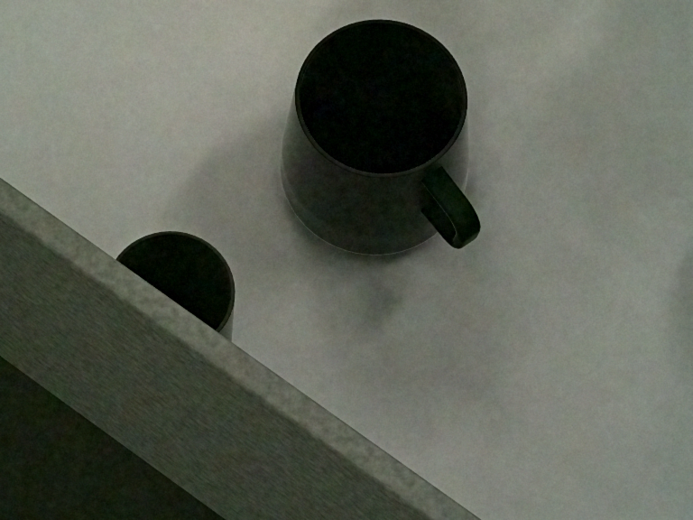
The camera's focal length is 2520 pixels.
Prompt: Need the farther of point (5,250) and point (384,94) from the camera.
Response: Point (384,94) is deeper.

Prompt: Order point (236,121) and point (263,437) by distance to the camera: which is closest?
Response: The nearer one is point (263,437).

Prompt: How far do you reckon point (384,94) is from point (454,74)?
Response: Roughly 0.12 meters in a straight line.

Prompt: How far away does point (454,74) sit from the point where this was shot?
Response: Around 1.56 meters.

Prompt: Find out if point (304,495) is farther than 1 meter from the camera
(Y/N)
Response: Y

